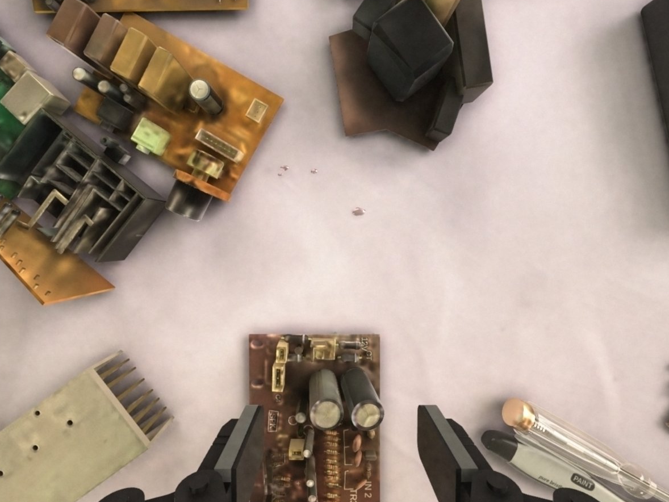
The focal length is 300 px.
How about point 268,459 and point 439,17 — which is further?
point 268,459

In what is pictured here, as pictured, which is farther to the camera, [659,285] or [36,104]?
[659,285]

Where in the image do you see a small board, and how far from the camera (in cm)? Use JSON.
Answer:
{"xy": [409, 44], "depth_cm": 14.1}

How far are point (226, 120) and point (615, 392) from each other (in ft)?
0.922

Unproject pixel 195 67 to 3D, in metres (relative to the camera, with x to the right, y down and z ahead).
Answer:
(-0.079, -0.104, 0.170)

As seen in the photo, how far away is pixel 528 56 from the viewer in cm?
17.7

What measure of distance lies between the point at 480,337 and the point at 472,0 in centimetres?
17.9

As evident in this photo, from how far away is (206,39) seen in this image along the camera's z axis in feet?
0.565

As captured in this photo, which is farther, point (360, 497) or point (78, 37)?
point (360, 497)

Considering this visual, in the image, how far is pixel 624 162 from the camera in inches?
7.13

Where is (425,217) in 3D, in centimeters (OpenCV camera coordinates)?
(5.3, -2.0, 18.1)

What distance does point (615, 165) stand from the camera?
0.594 feet

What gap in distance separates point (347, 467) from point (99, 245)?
0.189 metres

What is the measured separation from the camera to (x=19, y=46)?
170mm

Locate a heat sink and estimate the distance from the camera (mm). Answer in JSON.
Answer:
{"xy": [84, 435], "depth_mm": 155}

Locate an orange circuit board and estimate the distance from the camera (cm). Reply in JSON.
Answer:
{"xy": [199, 97], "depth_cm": 15.1}

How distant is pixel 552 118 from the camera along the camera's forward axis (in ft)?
0.587

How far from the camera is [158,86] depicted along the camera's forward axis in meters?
0.144

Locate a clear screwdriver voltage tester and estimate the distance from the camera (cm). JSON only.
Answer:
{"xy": [605, 464], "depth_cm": 17.1}

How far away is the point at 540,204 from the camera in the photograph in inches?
7.14

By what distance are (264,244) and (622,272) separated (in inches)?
8.38
